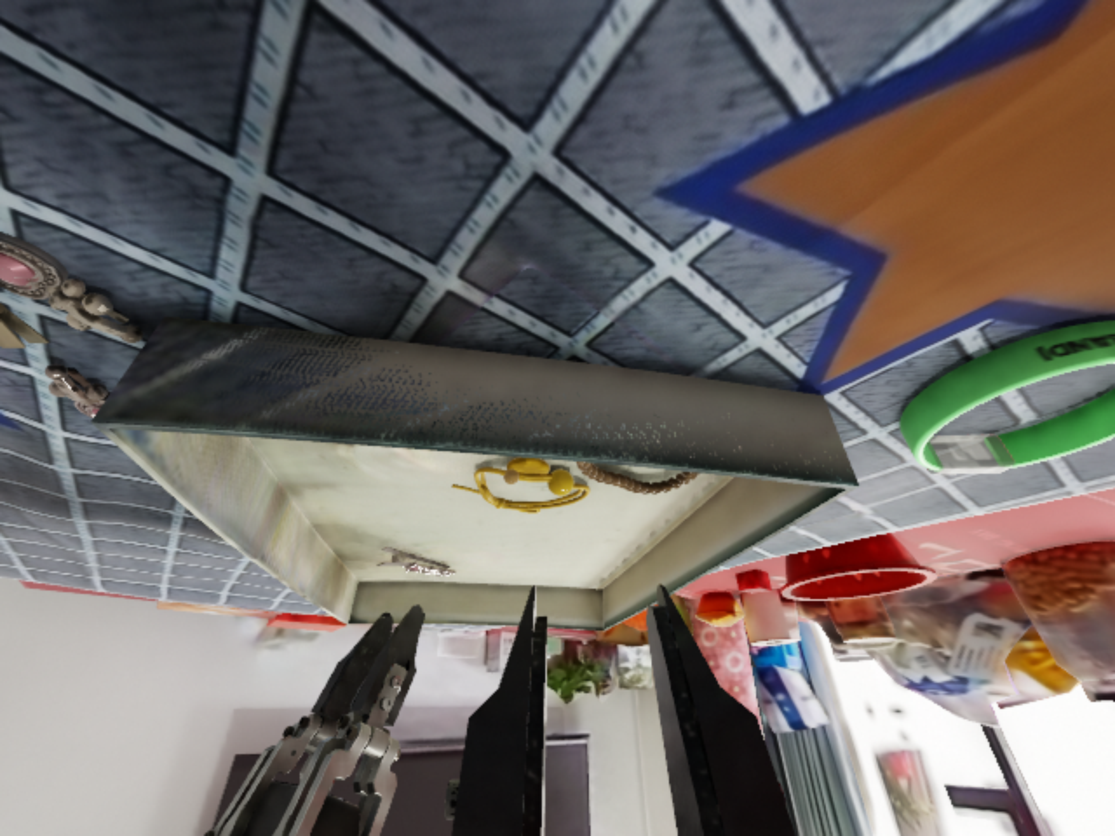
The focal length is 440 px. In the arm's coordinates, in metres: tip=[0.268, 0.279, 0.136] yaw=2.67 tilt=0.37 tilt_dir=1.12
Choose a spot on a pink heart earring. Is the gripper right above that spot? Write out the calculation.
Pink heart earring: at (37, 265)
Where the gripper would land: (586, 394)
Offset right in the image ≈ -0.134 m
Offset up in the image ≈ 0.054 m
Image right, in the arm's axes = (cos(yaw), sin(yaw)) = (cos(2.67), sin(2.67)) = (-0.891, 0.454)
Image up, in the arm's axes = (-sin(yaw), cos(yaw)) = (-0.454, -0.891)
Move = offset right · image right + offset up · image up = -0.134 · (-0.891, 0.454) + 0.054 · (-0.454, -0.891) = (0.095, -0.109) m
Target = tip + move = (0.268, 0.279) + (0.095, -0.109) = (0.363, 0.170) m
Distance to move = √(0.095² + (-0.109)²) = 0.145 m
Lined up (within 0.02 m)? 0.145 ≥ 0.02, so no
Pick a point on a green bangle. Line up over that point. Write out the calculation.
Green bangle: at (1067, 356)
Where the gripper would land: (586, 394)
Offset right in the image ≈ 0.133 m
Offset up in the image ≈ 0.027 m
Image right, in the arm's axes = (cos(yaw), sin(yaw)) = (cos(2.67), sin(2.67)) = (-0.891, 0.454)
Image up, in the arm's axes = (-sin(yaw), cos(yaw)) = (-0.454, -0.891)
Move = offset right · image right + offset up · image up = 0.133 · (-0.891, 0.454) + 0.027 · (-0.454, -0.891) = (-0.131, 0.036) m
Target = tip + move = (0.268, 0.279) + (-0.131, 0.036) = (0.137, 0.315) m
Distance to move = √((-0.131)² + 0.036²) = 0.136 m
Lined up before the move (within 0.02 m)? 0.136 ≥ 0.02, so no
